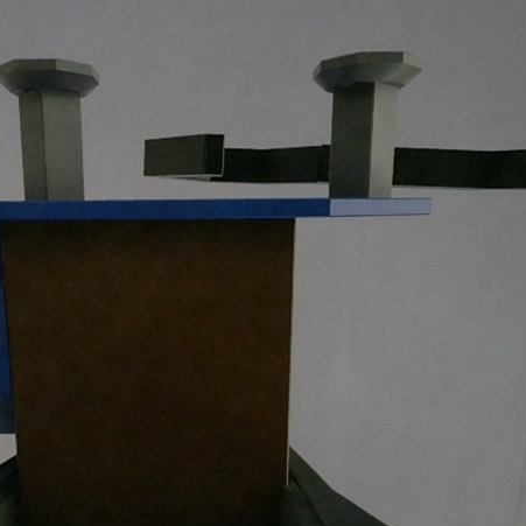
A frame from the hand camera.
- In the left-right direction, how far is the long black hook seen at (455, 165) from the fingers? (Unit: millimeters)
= right 77
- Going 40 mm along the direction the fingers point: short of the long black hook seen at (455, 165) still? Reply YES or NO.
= YES
